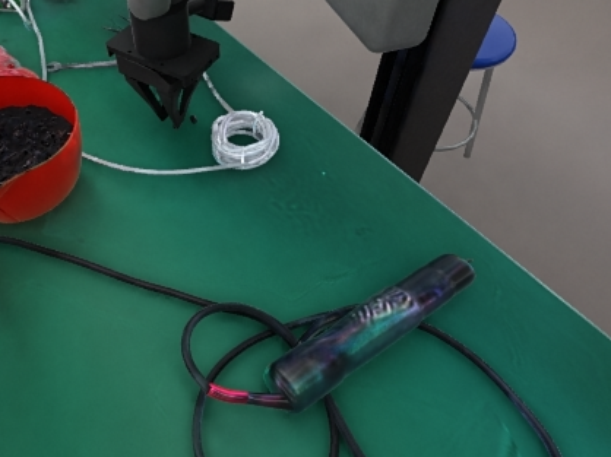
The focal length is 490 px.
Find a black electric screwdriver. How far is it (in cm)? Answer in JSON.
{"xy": [290, 387], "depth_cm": 36.5}
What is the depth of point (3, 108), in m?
0.529
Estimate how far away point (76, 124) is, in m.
0.468
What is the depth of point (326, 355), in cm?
37.8
